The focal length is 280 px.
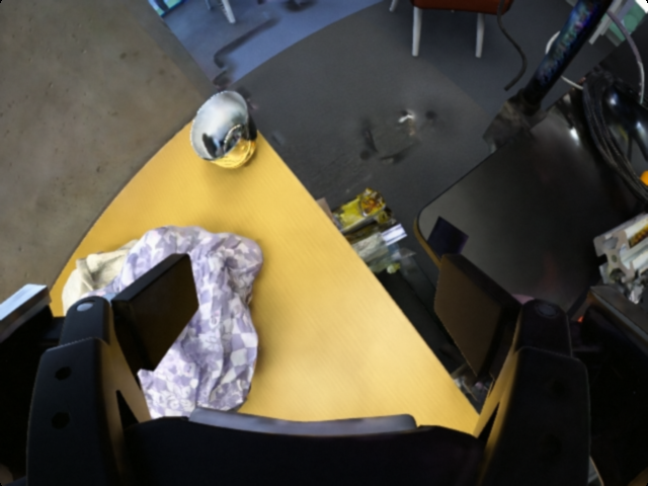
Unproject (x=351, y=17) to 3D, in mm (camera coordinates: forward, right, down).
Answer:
(1231, 161, -1301)

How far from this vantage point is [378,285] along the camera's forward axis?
0.278 metres

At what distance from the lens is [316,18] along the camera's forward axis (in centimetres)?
126.6

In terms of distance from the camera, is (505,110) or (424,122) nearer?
(505,110)

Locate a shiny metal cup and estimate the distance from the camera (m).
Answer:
[214,128], 0.313 m

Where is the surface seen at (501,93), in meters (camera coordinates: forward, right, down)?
(1.029, 0.871, -0.732)

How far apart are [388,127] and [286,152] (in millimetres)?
448

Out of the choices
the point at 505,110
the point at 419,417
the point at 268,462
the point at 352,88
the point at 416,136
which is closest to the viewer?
the point at 268,462

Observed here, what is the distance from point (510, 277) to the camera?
173 millimetres

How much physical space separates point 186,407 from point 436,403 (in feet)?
0.814

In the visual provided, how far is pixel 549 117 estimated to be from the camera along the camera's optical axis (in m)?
0.184

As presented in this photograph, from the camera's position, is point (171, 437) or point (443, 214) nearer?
point (171, 437)

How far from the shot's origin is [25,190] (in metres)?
0.213

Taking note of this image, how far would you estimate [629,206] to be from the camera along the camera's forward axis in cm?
15.6

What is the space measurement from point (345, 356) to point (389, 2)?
1894 millimetres

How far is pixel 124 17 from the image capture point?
16.5 centimetres

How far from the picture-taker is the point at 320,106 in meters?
1.147

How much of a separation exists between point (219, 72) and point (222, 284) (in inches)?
60.84
